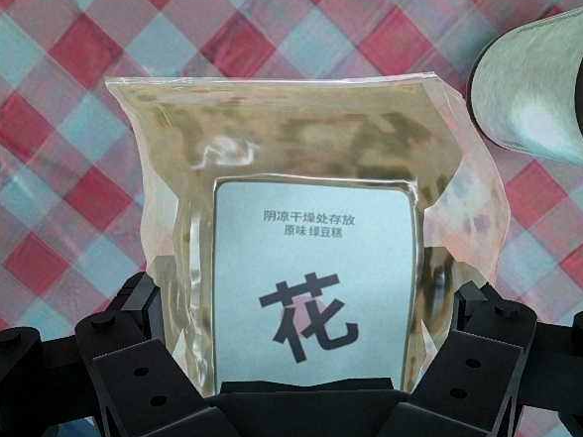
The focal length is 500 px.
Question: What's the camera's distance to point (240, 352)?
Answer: Around 0.120 m.

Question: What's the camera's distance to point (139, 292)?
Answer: Around 0.125 m.

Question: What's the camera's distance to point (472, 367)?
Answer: Around 0.085 m.

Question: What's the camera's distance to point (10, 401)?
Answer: Around 0.102 m.

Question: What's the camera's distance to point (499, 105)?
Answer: Around 0.233 m.

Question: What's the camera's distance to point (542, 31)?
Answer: Around 0.209 m.

